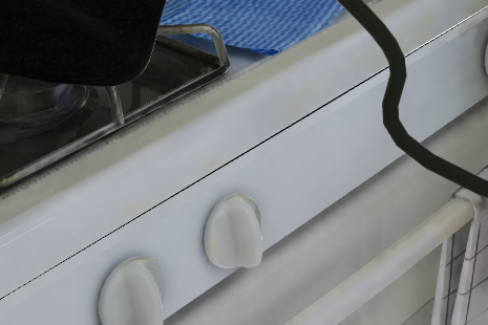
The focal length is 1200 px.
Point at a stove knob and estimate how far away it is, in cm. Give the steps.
Pixel: (237, 238)
Edges: (230, 194), (234, 267)
Span in pixels = √((234 − 230)² + (267 − 194)²) = 73 px
Real span ≈ 5.0 cm
Distance = focal length × real span ÷ span in pixels = 1200 × 5.0 ÷ 73 = 82.2 cm
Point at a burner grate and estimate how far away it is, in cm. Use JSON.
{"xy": [127, 117], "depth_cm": 79.6}
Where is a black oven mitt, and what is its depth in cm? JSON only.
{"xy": [50, 27], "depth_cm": 76.8}
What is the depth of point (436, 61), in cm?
96.7
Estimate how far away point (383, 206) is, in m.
0.954
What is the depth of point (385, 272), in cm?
87.9
